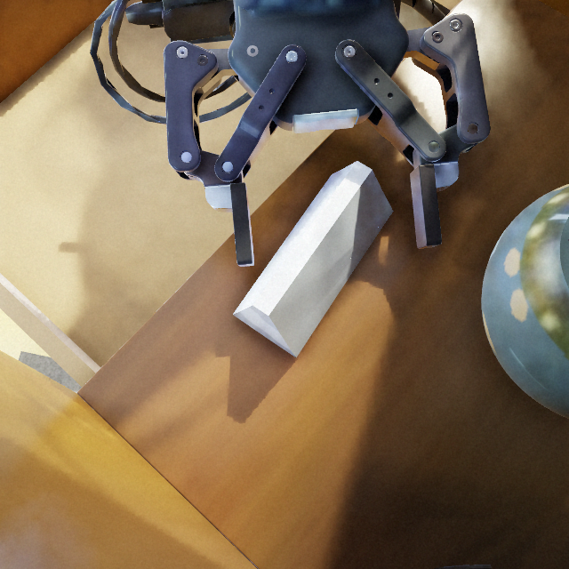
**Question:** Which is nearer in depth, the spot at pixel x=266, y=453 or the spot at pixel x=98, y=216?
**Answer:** spot at pixel x=266, y=453

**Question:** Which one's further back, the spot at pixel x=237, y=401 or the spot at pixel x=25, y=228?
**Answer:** spot at pixel x=25, y=228

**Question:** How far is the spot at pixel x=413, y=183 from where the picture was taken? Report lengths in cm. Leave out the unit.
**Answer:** 31.6

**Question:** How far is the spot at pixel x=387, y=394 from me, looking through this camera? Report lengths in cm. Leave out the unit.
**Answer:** 31.1

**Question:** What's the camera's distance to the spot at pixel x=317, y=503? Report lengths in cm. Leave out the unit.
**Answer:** 29.6

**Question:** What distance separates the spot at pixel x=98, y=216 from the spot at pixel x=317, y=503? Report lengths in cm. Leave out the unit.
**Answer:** 28.0

